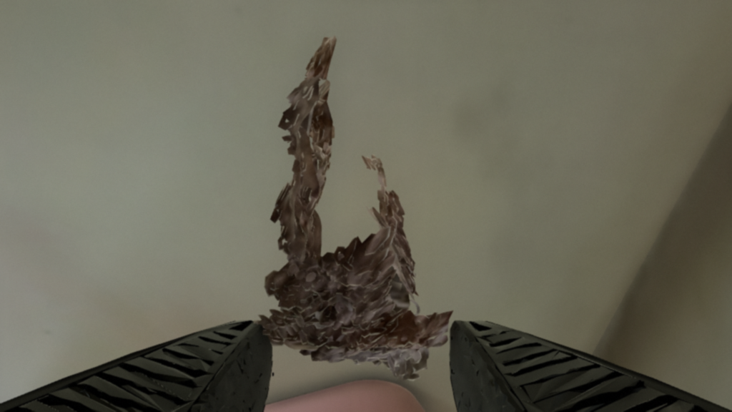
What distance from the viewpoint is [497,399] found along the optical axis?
63mm

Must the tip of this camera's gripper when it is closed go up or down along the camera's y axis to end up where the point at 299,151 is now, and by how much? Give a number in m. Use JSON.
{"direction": "up", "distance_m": 0.032}

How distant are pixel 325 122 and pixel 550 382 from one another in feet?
0.187

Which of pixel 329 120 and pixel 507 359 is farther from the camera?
pixel 329 120

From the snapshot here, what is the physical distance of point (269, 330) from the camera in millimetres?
85

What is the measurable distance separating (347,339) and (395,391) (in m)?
0.152

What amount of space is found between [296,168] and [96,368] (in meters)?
0.038

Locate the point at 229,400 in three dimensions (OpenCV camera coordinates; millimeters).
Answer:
(-17, 25, 67)

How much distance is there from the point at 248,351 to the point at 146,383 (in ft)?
0.054

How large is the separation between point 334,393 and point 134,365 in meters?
0.170

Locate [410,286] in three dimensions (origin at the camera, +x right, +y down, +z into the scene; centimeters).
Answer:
(0.7, 1.3, 8.3)

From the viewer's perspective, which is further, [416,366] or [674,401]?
[416,366]

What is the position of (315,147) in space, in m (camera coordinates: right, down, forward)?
(-0.008, -0.009, 0.086)

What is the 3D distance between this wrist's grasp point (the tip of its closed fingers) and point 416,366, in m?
0.011

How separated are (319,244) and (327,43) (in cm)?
3.3

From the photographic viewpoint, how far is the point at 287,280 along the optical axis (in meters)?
0.079

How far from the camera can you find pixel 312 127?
0.096 m

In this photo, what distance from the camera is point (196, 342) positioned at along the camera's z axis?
3.00 inches

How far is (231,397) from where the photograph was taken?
0.069 metres

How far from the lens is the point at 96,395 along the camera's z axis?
0.063 meters

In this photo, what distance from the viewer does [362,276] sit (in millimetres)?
76

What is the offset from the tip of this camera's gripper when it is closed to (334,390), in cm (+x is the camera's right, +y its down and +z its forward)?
(-1.3, 5.5, 13.4)

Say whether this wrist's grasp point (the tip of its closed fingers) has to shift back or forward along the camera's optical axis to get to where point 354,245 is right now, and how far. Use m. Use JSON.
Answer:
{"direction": "back", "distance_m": 0.021}

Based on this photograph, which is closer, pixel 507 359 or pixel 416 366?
pixel 507 359

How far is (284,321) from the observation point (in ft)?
0.274
